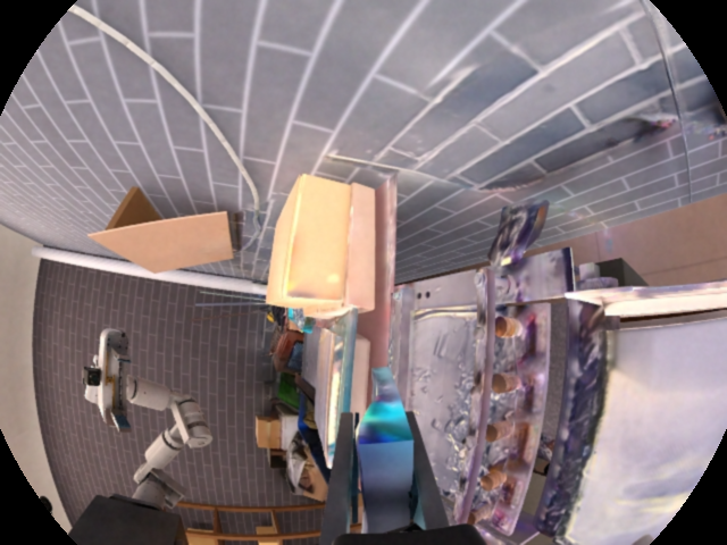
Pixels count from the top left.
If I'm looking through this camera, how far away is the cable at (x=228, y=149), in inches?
~14.0 in
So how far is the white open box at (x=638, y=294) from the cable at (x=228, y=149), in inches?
~18.7 in
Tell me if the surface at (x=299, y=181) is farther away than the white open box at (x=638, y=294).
yes
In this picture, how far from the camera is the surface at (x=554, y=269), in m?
~0.180 m
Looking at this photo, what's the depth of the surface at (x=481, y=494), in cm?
~19.4 cm
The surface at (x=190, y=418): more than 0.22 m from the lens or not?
yes
